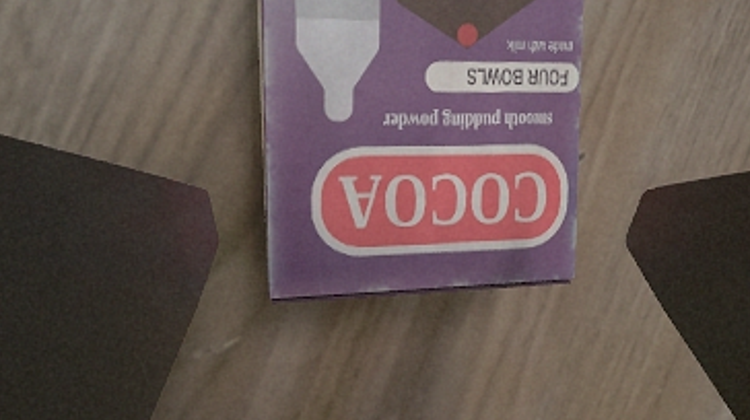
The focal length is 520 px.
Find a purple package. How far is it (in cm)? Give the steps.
Location: (427, 21)
Edge pixels: (260, 93), (581, 93)
Size in pixels = 581 - 260 = 321 px
Real size ≈ 7.4 cm
Distance from the camera = focal length * real size / size in pixels = 520 * 7.4 / 321 = 12.0 cm
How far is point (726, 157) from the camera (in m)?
0.18
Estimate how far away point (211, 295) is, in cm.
14.1
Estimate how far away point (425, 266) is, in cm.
11.9
